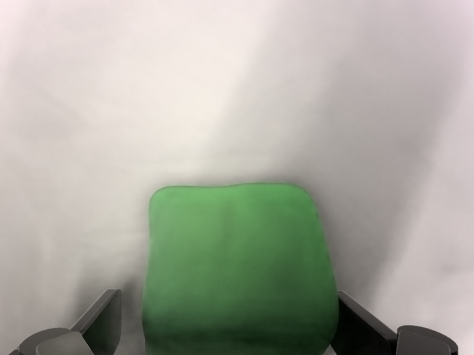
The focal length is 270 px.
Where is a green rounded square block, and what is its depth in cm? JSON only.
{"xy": [248, 280], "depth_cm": 10.1}
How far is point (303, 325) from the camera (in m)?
0.09
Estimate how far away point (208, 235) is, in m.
0.11
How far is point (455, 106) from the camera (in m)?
0.15
